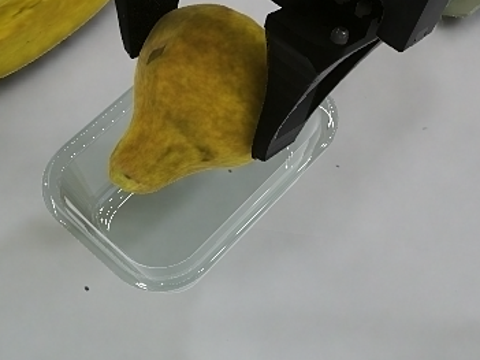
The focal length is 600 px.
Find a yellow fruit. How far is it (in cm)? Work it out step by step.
Pixel: (215, 66)
Edge pixels: (177, 179), (208, 4)
Size in pixels = sqrt((208 - 177)^2 + (179 - 4)^2) = 178 px
Actual size ≈ 7.3 cm
Depth = focal length * actual size / size in pixels = 600 * 7.3 / 178 = 24.6 cm
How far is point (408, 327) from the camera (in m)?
0.31
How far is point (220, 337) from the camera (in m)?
0.31
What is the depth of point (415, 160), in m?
0.35
